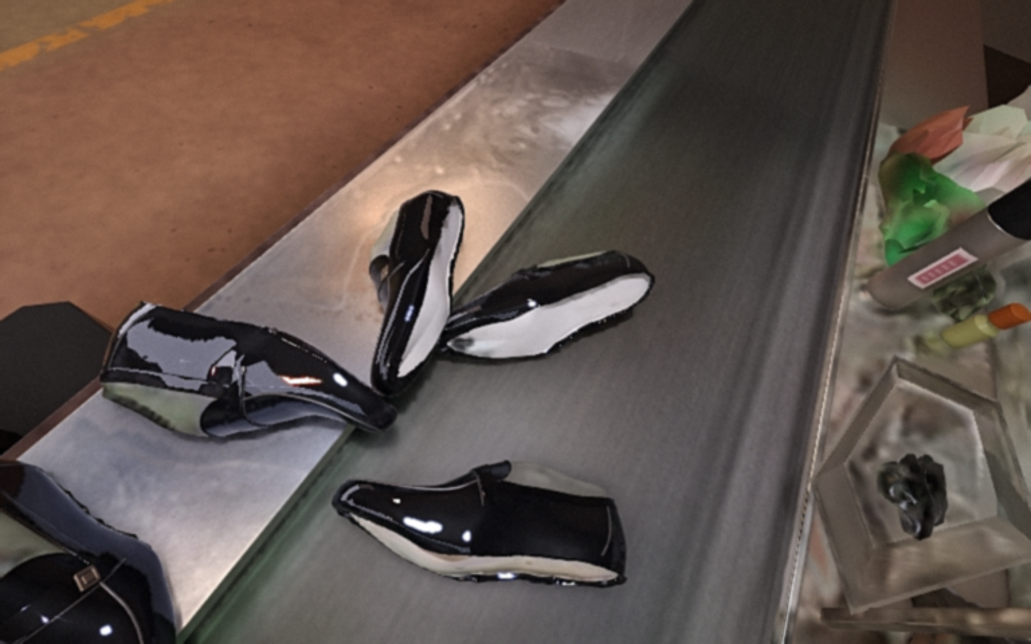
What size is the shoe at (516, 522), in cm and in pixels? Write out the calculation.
Actual size ~ 25.6 cm
Edge pixels: (343, 516), (622, 526)
Apparent size = sqrt((622 - 343)**2 + (526 - 516)**2) = 279 px
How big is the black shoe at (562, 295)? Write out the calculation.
Actual size ~ 24.7 cm
Edge pixels: (451, 356), (633, 257)
Apparent size = sqrt((633 - 451)**2 + (356 - 257)**2) = 207 px
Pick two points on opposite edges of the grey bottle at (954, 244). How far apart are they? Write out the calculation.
Actual size ~ 6.0 cm
Edge pixels: (946, 230), (971, 270)
Apparent size = sqrt((971 - 946)**2 + (270 - 230)**2) = 47 px
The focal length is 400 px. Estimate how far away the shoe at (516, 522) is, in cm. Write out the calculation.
Distance from the camera = focal length * actual size / apparent size = 400 * 25.6 / 279 = 36.7 cm
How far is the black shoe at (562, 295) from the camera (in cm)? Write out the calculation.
Distance from the camera = focal length * actual size / apparent size = 400 * 24.7 / 207 = 47.7 cm
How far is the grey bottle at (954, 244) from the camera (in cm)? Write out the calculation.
Distance from the camera = focal length * actual size / apparent size = 400 * 6.0 / 47 = 51.1 cm
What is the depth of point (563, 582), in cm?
38.6
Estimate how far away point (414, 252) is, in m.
0.413
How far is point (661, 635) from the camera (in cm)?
39.1
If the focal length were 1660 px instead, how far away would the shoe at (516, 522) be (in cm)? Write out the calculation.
Distance from the camera = focal length * actual size / apparent size = 1660 * 25.6 / 279 = 152.3 cm
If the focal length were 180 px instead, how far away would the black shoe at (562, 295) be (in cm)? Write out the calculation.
Distance from the camera = focal length * actual size / apparent size = 180 * 24.7 / 207 = 21.5 cm
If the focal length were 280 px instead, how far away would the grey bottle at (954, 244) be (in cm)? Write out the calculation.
Distance from the camera = focal length * actual size / apparent size = 280 * 6.0 / 47 = 35.7 cm
